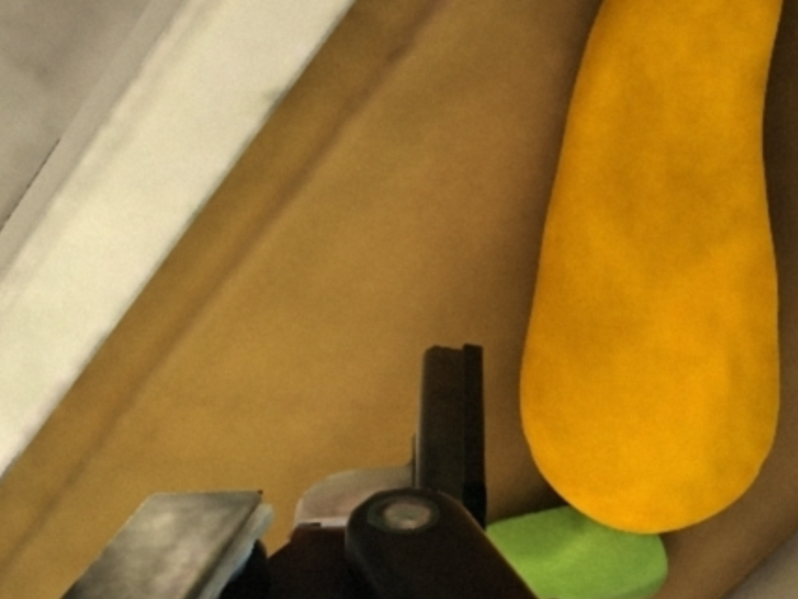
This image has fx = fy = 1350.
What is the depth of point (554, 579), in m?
0.254
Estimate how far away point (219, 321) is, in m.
0.227
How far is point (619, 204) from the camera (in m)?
0.191
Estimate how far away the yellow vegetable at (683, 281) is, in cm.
20.2
